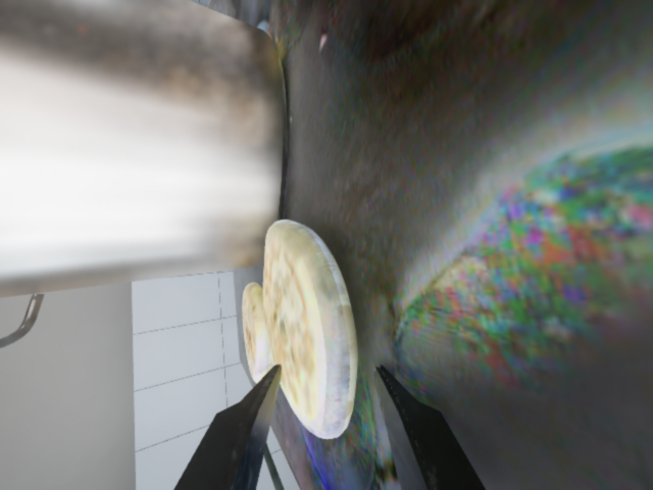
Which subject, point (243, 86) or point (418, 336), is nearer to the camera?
point (418, 336)

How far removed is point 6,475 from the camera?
103.9 centimetres

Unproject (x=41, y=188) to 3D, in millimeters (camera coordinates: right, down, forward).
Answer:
(-167, -33, 138)

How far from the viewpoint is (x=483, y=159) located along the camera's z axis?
61 mm

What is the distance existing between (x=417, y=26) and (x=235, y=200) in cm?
15.9

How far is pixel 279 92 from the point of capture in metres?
0.191

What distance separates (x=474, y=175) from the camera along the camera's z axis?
63 millimetres

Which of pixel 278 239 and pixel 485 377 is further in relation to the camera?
pixel 278 239

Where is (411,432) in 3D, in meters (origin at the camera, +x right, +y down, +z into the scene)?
(0.023, 0.050, 0.064)

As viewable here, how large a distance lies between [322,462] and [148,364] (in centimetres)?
159.6

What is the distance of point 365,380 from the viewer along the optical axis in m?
0.114

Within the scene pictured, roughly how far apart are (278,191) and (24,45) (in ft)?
0.502

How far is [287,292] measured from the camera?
13.6 cm

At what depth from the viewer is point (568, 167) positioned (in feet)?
0.155

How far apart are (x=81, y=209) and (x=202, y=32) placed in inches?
5.91

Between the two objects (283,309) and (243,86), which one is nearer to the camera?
(283,309)

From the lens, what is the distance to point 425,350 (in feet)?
0.266
